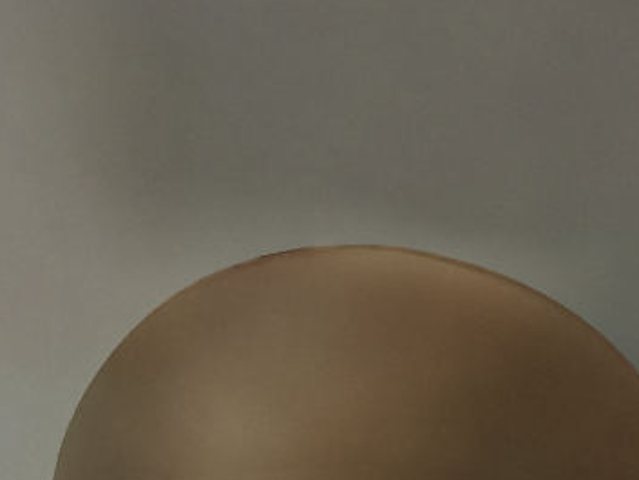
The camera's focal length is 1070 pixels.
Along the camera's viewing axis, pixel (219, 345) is 11.1 centimeters out.
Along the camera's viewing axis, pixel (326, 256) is 10.8 centimeters out.
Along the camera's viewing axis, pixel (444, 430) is 11.2 centimeters out.
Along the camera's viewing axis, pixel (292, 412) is 11.3 centimeters out.
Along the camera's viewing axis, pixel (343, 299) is 10.9 centimeters out.
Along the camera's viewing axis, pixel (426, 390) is 11.1 centimeters out.
